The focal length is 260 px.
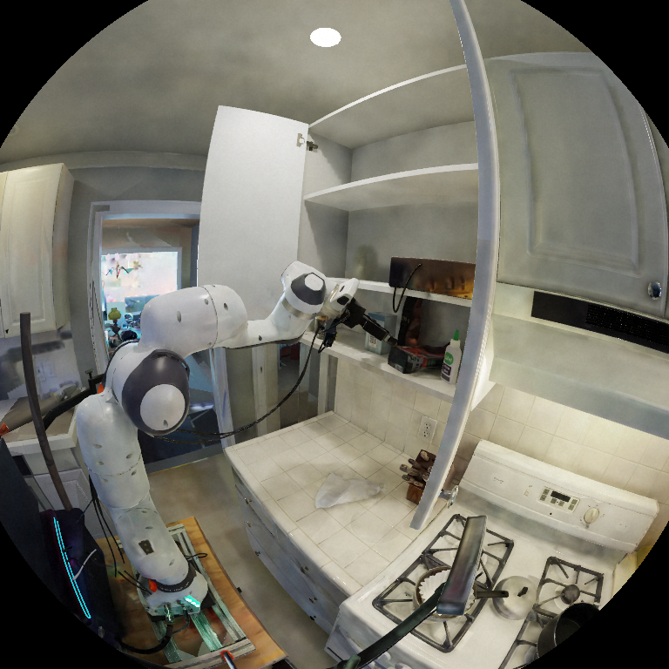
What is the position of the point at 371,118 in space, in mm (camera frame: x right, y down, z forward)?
(137, -802, 741)

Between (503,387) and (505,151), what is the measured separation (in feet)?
2.24

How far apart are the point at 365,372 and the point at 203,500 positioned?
1.61m

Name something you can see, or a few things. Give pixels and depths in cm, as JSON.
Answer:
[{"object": "cupboard door", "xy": [461, 415], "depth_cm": 21.1}, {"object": "counter drawer", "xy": [296, 574], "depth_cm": 69.8}, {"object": "crumpled white sheet", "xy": [344, 489], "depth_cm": 83.7}, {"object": "burner grate", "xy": [379, 600], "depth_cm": 40.6}]

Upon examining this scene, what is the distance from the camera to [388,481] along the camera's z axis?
885 mm

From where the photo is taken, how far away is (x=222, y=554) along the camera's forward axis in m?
1.14

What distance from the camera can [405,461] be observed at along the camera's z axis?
1.00 meters

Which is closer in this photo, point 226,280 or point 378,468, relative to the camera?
point 226,280

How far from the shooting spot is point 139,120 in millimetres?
737

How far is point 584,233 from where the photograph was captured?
304 mm

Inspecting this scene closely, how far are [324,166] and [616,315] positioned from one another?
1118 millimetres

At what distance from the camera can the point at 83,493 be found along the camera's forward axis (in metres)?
0.78

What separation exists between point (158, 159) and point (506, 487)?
7.879 ft

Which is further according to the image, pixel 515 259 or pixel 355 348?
pixel 355 348

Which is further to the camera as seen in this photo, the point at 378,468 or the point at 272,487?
the point at 378,468

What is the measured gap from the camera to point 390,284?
70.3 centimetres

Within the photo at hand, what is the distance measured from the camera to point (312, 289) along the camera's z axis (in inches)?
22.67

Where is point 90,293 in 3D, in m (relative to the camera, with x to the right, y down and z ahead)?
(-1.523, -0.258, 1.130)
